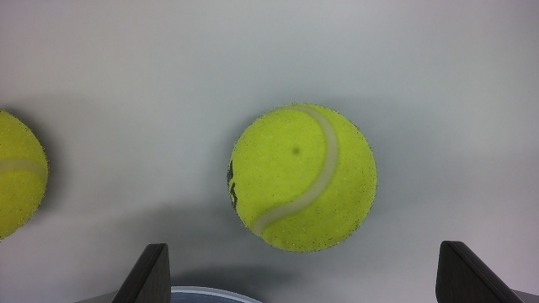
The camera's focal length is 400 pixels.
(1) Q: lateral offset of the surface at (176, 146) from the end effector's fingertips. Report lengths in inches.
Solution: Left by 2.4 in.
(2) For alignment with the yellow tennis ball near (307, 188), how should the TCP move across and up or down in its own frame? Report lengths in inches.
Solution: Right by 0.1 in, up by 0.7 in.
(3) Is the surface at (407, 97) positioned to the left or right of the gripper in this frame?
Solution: Right.
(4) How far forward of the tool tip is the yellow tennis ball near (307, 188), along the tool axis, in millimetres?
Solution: 14 mm.
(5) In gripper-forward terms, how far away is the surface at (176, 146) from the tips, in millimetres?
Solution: 80 mm.
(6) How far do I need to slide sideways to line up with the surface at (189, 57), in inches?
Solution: Left by 2.0 in.
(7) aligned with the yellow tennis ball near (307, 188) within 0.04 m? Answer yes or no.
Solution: Yes.
